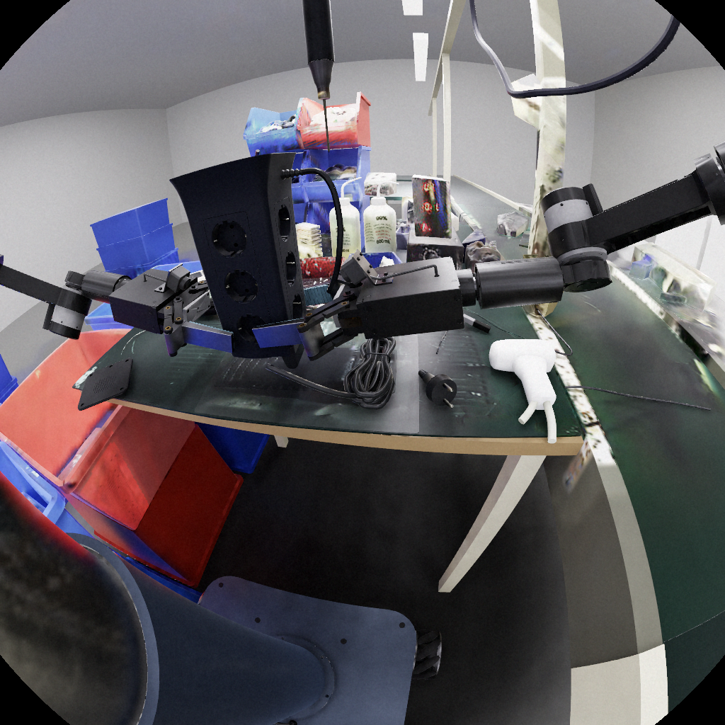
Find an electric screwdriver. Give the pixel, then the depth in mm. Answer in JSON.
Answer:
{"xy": [316, 62], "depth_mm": 285}

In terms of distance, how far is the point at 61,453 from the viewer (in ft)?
2.287

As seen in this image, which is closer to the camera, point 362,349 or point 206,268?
point 206,268

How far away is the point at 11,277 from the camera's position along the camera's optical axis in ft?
0.857

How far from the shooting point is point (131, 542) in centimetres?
66.8

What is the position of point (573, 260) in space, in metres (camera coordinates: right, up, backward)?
(0.207, 0.100, -0.258)

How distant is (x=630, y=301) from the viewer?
2.112 feet

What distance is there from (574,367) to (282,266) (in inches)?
17.58

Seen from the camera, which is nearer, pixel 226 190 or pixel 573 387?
pixel 226 190

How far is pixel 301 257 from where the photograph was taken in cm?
71.2

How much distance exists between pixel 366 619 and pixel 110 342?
3.328ft

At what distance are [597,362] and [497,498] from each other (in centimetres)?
28.1

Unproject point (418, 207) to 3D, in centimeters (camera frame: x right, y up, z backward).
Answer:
(12.3, 33.8, -63.6)

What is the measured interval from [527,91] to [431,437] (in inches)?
15.49

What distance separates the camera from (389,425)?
333 mm

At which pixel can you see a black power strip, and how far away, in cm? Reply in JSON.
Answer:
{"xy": [234, 251], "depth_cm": 28.2}

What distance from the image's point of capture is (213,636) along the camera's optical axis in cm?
15.0

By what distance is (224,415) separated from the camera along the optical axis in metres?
0.350

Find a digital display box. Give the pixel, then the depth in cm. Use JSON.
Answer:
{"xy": [432, 193], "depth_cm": 61.2}

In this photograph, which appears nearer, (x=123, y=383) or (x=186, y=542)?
(x=123, y=383)
